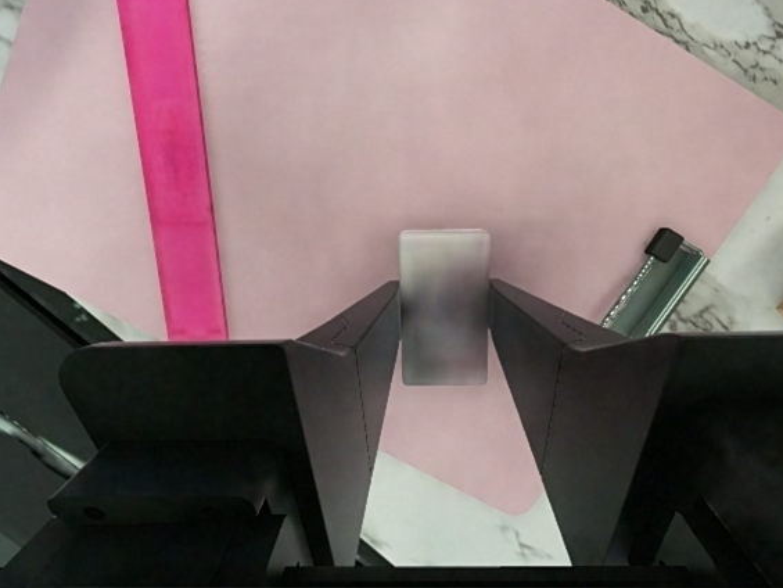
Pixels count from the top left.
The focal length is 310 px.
In the photo, does the flat pink strip at <154, 42> appear to the left of the hand? (Y/N) Y
vertical distance from gripper axis to the flat pink strip at <154, 42> (gripper frame), in mm? Count down as positive. -88
If the end effector travels 87 mm straight along where it's pointed, does it stop short of the flat pink strip at <154, 42>? (Y/N) N
